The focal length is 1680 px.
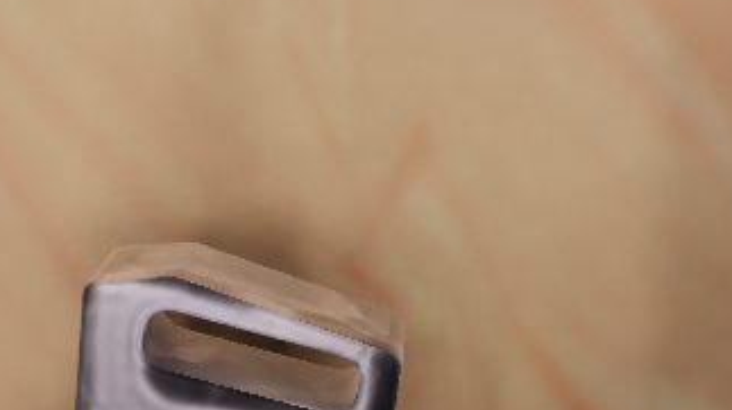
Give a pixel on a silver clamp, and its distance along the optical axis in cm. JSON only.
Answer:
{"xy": [146, 393], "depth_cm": 13.2}

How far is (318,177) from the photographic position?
0.157 metres

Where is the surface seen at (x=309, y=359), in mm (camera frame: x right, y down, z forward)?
(-5, 15, 160)

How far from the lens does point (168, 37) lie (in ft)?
0.504

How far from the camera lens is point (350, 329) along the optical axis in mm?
132

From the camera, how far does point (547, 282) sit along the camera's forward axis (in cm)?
16.1

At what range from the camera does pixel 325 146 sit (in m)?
0.157

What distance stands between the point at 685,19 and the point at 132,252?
0.057 m

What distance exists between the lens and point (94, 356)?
132 mm

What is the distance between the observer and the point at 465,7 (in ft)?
0.512

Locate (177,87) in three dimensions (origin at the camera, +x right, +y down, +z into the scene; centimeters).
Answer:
(-1.7, -1.1, 15.5)

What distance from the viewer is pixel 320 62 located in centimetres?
15.6
